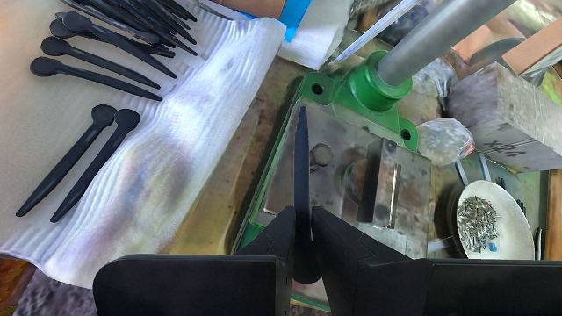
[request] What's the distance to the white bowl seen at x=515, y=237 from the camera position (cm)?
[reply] Roughly 26.2 cm.
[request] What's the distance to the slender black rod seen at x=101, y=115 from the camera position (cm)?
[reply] Roughly 17.4 cm.
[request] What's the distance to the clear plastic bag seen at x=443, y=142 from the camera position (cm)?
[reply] Roughly 25.0 cm.
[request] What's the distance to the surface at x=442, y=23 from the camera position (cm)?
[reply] Roughly 14.7 cm.
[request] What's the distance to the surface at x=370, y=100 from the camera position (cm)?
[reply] Roughly 21.5 cm.
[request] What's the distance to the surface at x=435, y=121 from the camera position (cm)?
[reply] Roughly 26.0 cm.
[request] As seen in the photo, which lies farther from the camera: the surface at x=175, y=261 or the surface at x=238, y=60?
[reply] The more distant is the surface at x=238, y=60.
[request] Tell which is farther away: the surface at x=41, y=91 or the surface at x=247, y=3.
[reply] My answer is the surface at x=247, y=3.
